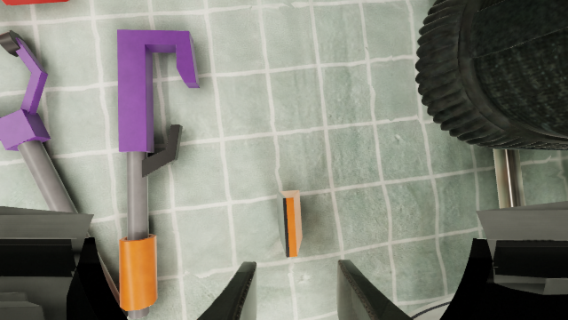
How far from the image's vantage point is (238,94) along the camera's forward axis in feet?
0.698

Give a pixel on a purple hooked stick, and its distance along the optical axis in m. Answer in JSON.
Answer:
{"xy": [130, 51], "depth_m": 0.192}

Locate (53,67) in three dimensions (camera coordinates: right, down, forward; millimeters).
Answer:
(-161, -65, 201)

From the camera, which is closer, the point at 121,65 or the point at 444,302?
the point at 444,302

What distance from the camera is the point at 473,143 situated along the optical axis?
0.480ft

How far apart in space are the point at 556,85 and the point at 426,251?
6.12 inches

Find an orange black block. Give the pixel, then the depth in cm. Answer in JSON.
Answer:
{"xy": [288, 204], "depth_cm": 16.4}

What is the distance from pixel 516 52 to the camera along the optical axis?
0.108 m

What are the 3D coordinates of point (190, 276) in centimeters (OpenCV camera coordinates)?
(-6.8, 8.4, 20.7)

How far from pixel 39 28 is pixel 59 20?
0.049 ft

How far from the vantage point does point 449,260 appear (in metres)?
0.225

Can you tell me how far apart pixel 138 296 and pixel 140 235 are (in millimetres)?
38

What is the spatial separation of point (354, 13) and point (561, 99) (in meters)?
0.155

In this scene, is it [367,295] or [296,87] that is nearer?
[367,295]

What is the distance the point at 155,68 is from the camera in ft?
0.679

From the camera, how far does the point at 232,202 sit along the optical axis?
0.213 m

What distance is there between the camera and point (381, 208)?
0.710ft

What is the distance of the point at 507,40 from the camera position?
4.20 inches

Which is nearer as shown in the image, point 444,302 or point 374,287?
point 374,287
